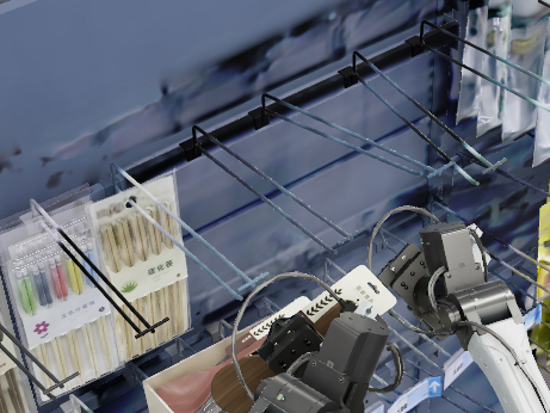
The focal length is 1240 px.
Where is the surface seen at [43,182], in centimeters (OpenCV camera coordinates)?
(-29.5, -3.1, 159.8)

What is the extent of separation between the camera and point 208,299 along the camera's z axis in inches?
75.33

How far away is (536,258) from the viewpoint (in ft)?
7.746

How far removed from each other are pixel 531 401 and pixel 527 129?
64.4 cm

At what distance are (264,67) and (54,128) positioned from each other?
32.2 centimetres

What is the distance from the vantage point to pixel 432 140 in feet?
6.690

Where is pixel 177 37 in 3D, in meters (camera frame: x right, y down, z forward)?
(-0.125, -0.216, 1.609)

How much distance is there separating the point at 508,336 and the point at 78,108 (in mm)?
601

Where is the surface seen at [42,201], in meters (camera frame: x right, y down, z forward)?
(-0.300, -0.007, 1.614)

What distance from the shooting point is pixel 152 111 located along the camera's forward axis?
164.8 cm

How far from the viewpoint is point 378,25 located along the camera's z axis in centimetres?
182.6

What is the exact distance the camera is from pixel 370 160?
6.487ft

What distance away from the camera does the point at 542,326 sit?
229.8 centimetres

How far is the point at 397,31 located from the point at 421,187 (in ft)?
1.109

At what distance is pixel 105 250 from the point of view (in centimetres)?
159.1

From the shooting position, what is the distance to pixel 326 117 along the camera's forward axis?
1861mm

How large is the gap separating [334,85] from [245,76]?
0.136m
